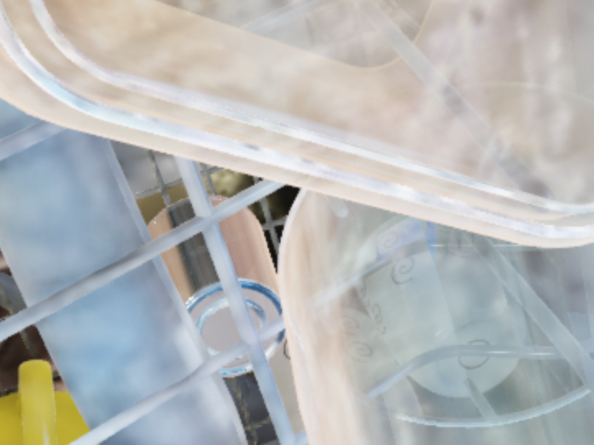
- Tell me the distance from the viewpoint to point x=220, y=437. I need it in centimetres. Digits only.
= 23.6
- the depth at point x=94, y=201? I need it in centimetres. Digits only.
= 20.0
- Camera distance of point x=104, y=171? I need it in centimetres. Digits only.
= 20.1
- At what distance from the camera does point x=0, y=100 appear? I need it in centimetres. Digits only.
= 18.7
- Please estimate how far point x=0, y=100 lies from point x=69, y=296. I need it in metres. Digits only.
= 0.039
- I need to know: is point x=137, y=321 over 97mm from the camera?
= yes
